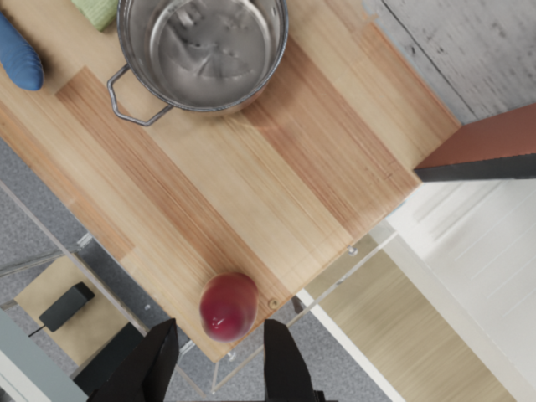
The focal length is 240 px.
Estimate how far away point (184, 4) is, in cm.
16.2
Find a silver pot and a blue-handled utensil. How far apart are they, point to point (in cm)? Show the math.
Silver pot: pixel (239, 52), depth ≈ 16.3 cm
Blue-handled utensil: pixel (18, 69), depth ≈ 14.5 cm
Offset across the image ≈ 13.5 cm
Depth offset = 16.3 - 14.5 = 1.8 cm
Distance = sqrt(offset across the image^2 + depth offset^2) = sqrt(13.5^2 + 1.8^2) = 13.6 cm
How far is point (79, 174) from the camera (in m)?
0.17
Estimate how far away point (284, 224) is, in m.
0.17
